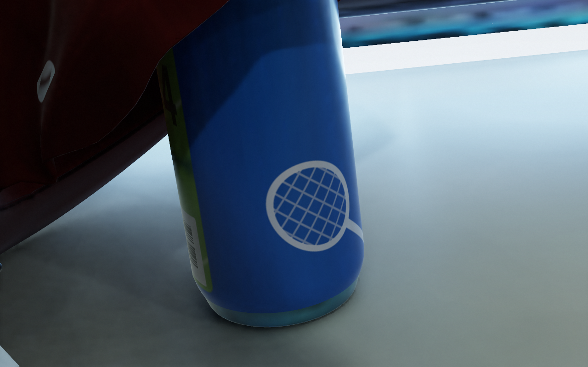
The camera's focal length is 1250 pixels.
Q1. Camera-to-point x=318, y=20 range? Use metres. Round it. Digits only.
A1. 0.44

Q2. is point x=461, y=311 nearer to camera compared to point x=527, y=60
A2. Yes

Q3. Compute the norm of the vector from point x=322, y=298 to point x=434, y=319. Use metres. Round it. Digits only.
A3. 0.04

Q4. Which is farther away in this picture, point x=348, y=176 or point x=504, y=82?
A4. point x=504, y=82

